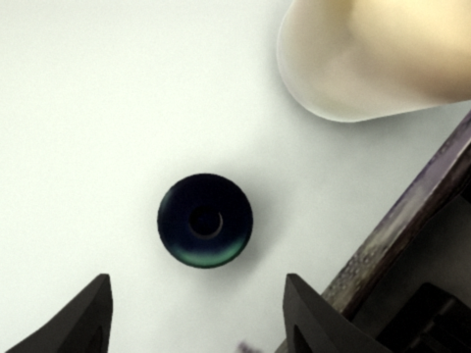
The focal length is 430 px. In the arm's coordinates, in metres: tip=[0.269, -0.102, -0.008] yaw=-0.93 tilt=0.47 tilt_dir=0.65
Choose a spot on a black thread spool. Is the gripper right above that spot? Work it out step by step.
Black thread spool: pixel (203, 219)
Where the gripper would land: (198, 267)
Offset right in the picture ≈ 0.002 m
Offset up in the picture ≈ 0.017 m
Picture right, in the arm's axes = (cos(yaw), sin(yaw)) = (cos(-0.93), sin(-0.93)) = (0.598, -0.802)
Picture up, in the arm's axes = (-sin(yaw), cos(yaw)) = (0.802, 0.598)
Move = offset right * picture right + offset up * picture up = 0.002 * (0.598, -0.802) + 0.017 * (0.802, 0.598) = (0.015, 0.009) m
Target = tip + move = (0.269, -0.102) + (0.015, 0.009) = (0.284, -0.093) m
Length of the move = sqrt(0.015^2 + 0.009^2) = 0.017 m
Lined up (within 0.02 m)? 0.017 < 0.02, so yes
